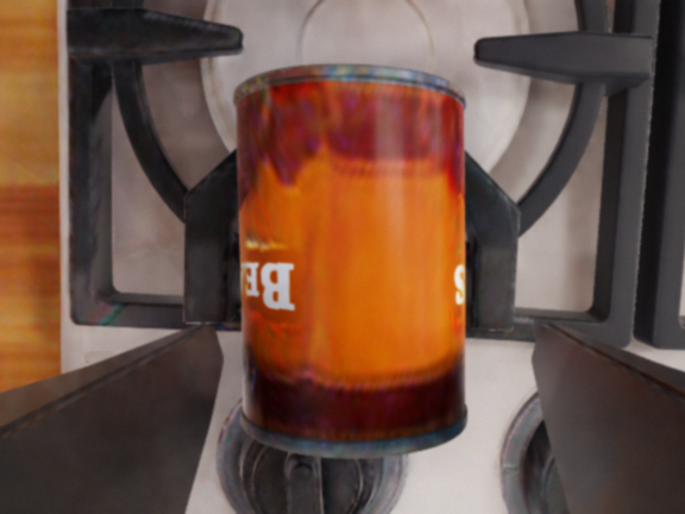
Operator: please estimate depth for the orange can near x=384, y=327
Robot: 101 mm
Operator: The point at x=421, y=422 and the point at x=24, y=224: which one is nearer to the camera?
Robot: the point at x=421, y=422
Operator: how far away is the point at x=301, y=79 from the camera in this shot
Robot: 102 mm
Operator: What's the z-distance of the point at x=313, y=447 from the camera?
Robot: 102 mm
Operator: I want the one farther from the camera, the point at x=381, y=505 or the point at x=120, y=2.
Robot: the point at x=381, y=505
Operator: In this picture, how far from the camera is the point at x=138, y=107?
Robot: 144 mm
